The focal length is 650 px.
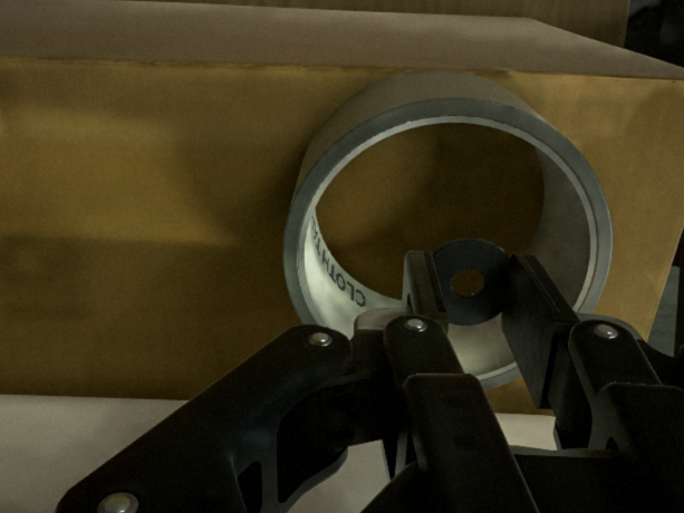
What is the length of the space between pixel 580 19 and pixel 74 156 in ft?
1.178

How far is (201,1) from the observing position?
0.438 metres

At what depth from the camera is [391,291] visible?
234 mm

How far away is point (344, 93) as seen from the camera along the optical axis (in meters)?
0.204

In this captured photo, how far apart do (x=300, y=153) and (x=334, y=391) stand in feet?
0.373

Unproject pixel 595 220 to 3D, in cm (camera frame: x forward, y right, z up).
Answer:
(16.9, 6.6, 0.9)

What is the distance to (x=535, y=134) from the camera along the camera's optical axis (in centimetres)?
16.0

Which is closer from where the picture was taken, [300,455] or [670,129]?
[300,455]

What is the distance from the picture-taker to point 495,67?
8.12 inches

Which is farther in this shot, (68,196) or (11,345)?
(11,345)

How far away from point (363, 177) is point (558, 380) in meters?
0.106

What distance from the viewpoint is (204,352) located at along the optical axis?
24.7 cm

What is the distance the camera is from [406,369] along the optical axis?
0.358 feet

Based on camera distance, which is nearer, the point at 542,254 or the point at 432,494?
the point at 432,494

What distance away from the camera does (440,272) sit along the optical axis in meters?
0.166

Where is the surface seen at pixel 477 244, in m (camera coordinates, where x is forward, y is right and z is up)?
(0.163, 0.034, 0.003)
